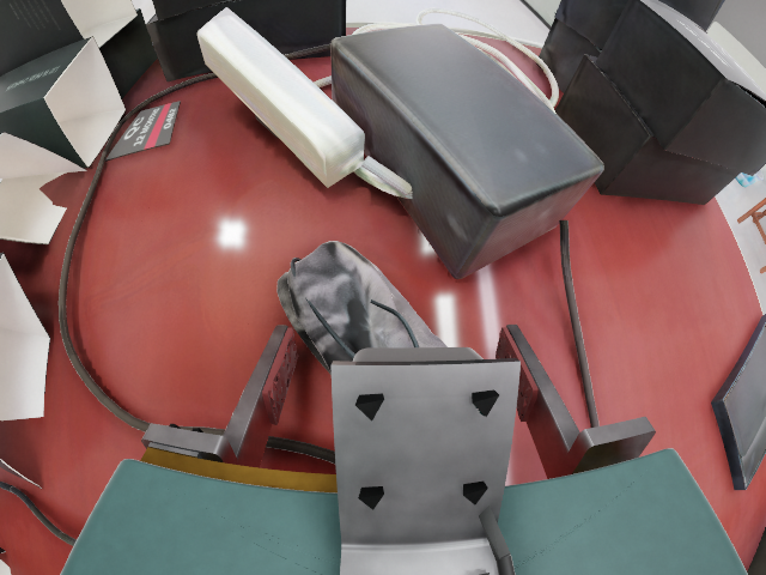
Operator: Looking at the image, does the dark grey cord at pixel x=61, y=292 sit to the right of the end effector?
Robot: no
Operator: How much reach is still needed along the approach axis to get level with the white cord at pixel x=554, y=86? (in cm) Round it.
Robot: 20 cm.
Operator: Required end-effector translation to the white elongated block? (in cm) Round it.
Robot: 5 cm left, 10 cm up and 7 cm forward from the fingertips.
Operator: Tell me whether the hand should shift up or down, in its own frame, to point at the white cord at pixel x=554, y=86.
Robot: For pointing at the white cord at pixel x=554, y=86, the required vertical shift in the gripper frame is up.
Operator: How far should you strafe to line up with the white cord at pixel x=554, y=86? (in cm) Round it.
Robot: That's 16 cm right.
